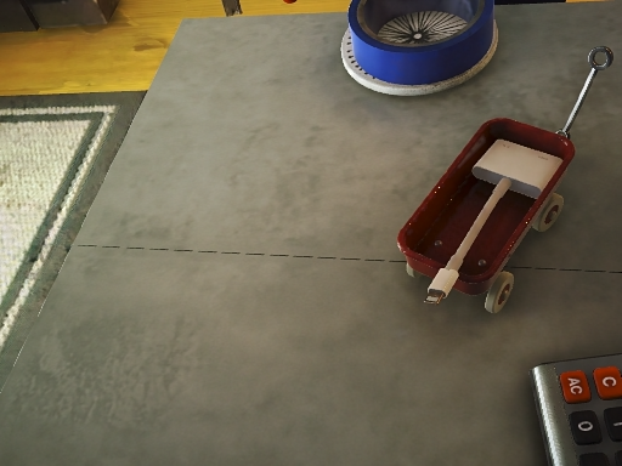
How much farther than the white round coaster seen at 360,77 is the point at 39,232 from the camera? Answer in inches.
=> 41.7 inches
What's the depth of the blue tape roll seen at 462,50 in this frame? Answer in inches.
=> 17.4 inches
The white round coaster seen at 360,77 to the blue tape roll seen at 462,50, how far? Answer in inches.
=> 2.7 inches
